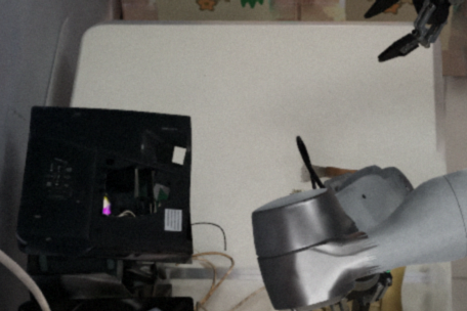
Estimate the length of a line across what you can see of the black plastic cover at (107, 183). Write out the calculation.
Physical size ≈ 22.8 cm
Edges: (23, 178), (190, 189)
Apparent size = sqrt((190 - 23)^2 + (189 - 178)^2) = 167 px
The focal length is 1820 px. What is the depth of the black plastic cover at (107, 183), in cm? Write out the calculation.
Depth = focal length * physical size / apparent size = 1820 * 22.8 / 167 = 248.5 cm
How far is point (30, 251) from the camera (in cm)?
240.7
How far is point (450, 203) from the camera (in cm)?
183.3
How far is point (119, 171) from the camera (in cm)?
252.7
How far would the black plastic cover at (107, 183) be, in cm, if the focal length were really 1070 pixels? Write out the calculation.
Depth = focal length * physical size / apparent size = 1070 * 22.8 / 167 = 146.1 cm
